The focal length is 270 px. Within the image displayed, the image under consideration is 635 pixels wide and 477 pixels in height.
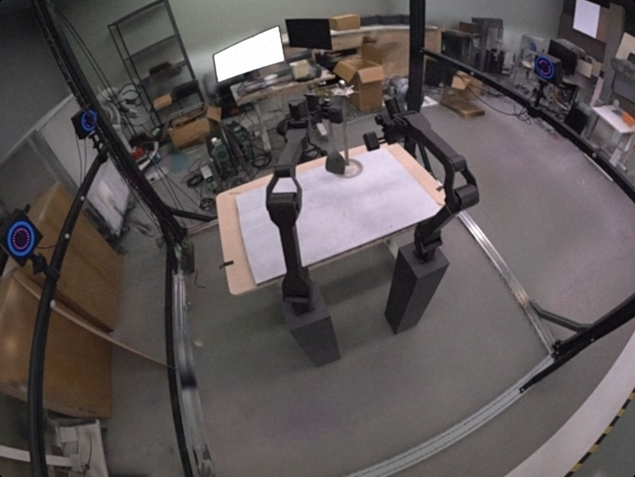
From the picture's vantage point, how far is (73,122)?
889mm

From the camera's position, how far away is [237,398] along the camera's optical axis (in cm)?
127.3

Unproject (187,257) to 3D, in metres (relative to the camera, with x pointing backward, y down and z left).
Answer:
(-1.846, 0.139, 0.954)

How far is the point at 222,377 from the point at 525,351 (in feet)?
5.808

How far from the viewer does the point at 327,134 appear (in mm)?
2635

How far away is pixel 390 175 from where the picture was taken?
119.5 cm

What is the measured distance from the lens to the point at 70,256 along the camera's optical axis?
1329mm

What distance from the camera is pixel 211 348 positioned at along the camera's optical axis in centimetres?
146.4

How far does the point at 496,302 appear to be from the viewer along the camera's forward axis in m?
1.391

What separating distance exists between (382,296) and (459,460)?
1048mm

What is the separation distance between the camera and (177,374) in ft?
4.500

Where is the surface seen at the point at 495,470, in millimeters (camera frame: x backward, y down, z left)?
(-820, 1189, -912)

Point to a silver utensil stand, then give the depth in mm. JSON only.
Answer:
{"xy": [351, 171], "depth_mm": 1223}

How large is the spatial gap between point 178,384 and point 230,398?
36.7cm

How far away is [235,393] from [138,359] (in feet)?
2.525

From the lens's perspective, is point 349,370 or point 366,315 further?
point 366,315

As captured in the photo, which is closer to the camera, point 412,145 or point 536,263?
point 536,263

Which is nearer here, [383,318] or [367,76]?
[383,318]
